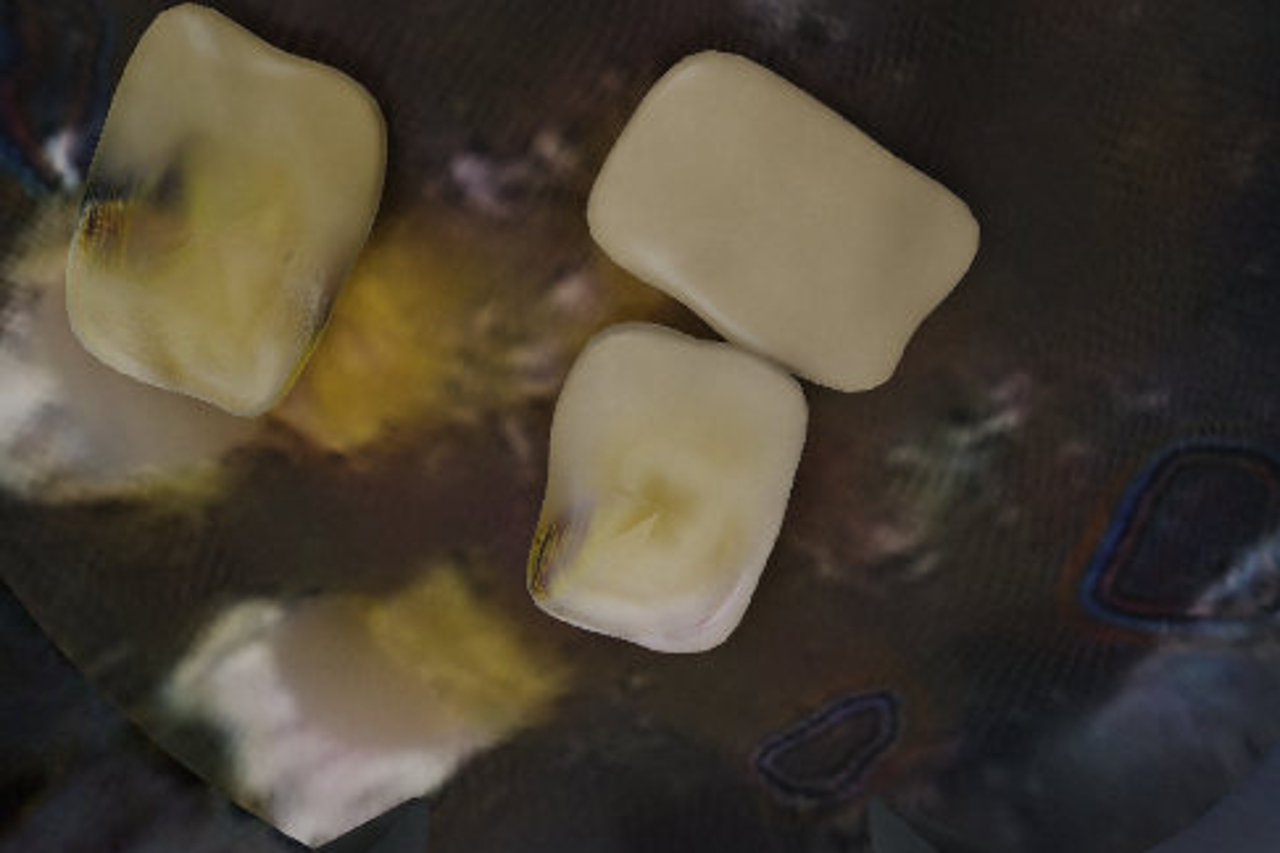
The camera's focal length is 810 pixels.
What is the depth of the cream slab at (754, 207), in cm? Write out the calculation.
Physical span ≈ 7.2 cm
Edges: (629, 123), (921, 320)
Apparent span = √((921 - 629)² + (320 - 123)²) = 352 px
Depth = focal length · physical span / apparent span = 810 · 7.2 / 352 = 16.6 cm
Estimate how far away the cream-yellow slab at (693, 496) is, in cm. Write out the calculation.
Physical span ≈ 5.2 cm
Edges: (550, 457), (782, 521)
Apparent span = √((782 - 550)² + (521 - 457)²) = 241 px
Depth = focal length · physical span / apparent span = 810 · 5.2 / 241 = 17.5 cm
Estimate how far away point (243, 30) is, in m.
0.152
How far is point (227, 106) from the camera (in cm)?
15.1
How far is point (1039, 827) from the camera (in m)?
0.187
